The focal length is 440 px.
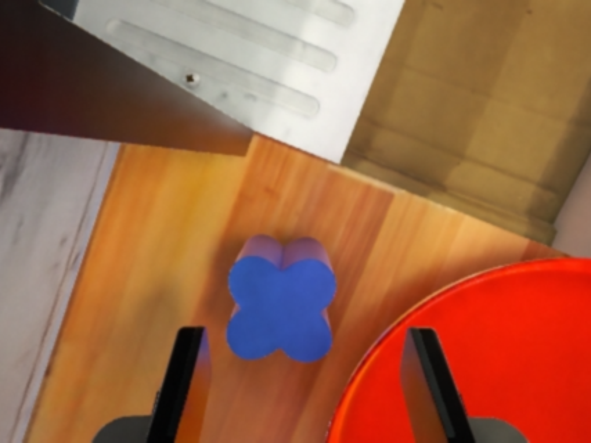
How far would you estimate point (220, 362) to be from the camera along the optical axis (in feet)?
0.623

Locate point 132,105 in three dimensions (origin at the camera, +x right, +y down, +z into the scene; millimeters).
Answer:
(-23, -16, 61)

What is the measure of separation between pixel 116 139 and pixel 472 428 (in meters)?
0.092

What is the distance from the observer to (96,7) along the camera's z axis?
0.555 feet

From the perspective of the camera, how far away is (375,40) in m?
0.171

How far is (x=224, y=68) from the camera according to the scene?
174 millimetres

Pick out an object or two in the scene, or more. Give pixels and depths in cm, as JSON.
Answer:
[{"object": "blue block", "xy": [294, 323], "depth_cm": 14.5}]

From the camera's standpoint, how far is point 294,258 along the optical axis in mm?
149

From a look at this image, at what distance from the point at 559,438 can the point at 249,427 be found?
13.4cm

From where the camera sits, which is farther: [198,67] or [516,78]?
[516,78]

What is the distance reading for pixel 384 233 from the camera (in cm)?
18.2

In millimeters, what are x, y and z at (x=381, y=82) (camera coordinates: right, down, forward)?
(53, -86, 272)

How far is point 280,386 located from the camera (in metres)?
0.192

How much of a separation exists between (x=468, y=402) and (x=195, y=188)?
0.146m

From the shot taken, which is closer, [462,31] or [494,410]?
[494,410]

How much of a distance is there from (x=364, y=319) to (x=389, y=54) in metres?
0.168

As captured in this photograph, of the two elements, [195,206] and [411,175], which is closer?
[195,206]

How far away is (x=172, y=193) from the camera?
0.587 ft
